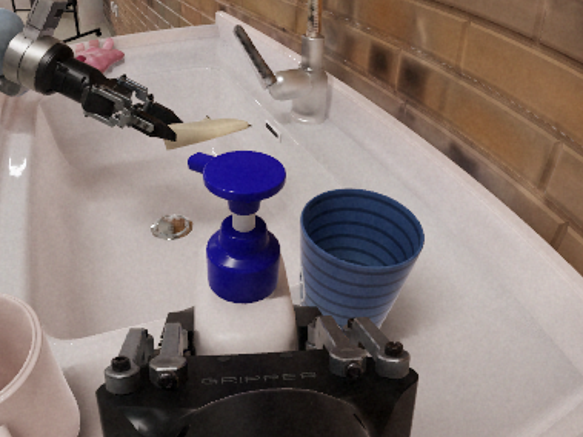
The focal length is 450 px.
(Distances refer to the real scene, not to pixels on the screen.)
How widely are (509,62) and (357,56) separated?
0.253 meters

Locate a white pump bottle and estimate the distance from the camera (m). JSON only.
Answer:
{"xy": [237, 260], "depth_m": 0.170}

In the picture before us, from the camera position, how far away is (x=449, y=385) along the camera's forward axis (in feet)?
0.978

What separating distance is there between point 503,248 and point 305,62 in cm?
34.2

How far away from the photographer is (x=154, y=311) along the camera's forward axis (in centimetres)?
50.4

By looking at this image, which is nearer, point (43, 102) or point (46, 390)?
point (46, 390)

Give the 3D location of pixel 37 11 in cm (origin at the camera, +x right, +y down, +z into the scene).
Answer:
(-29.5, -25.8, 44.0)

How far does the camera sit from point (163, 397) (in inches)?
4.26

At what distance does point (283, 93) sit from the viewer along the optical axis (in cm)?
55.8

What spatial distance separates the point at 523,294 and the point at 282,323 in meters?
0.287

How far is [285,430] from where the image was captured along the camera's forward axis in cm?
7.4

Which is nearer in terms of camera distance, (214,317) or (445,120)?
(214,317)

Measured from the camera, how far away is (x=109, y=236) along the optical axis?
1.972ft

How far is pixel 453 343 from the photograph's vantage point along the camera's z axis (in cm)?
32.9

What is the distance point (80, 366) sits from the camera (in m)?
0.279

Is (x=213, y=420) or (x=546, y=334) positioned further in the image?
(x=546, y=334)

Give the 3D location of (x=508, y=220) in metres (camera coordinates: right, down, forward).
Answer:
(0.196, 0.000, 0.373)

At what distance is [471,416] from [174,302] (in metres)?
0.366
